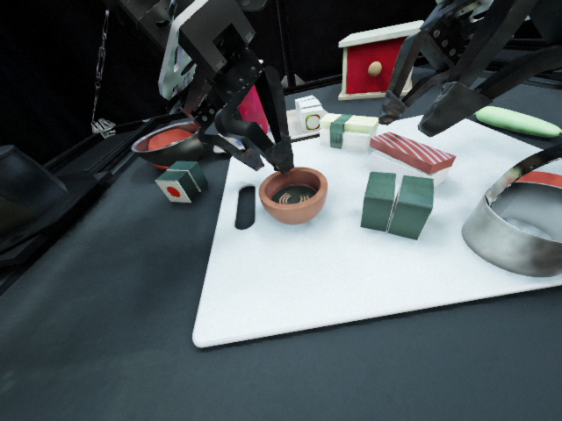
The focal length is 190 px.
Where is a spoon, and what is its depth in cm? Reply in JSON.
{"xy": [526, 122], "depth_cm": 23.2}
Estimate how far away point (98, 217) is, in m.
0.276
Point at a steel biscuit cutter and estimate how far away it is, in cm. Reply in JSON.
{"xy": [504, 236], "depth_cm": 11.8}
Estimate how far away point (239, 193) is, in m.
0.257
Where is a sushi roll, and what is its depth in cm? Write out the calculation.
Position in the image: (409, 207)
Edges: (405, 237), (420, 177)
Apparent span = √((420 − 405)² + (237 − 177)²) = 62 px
Actual span ≈ 4.9 cm
Distance = focal length × actual span ÷ apparent span = 190 × 4.9 ÷ 62 = 15.0 cm
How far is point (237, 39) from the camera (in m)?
0.108
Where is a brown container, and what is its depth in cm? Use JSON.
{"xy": [300, 196], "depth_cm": 20.1}
